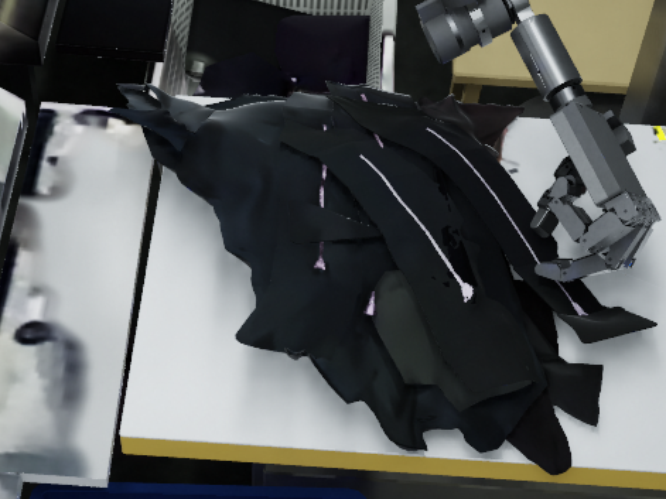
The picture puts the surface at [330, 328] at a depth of 1.5 meters.
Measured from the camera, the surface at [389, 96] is 1.8 meters away.
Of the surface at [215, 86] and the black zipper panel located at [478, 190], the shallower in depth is the black zipper panel located at [478, 190].
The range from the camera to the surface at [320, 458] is 1.5 meters.
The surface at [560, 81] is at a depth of 1.6 meters.
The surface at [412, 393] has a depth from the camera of 1.5 meters.
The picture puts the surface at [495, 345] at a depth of 1.6 meters.
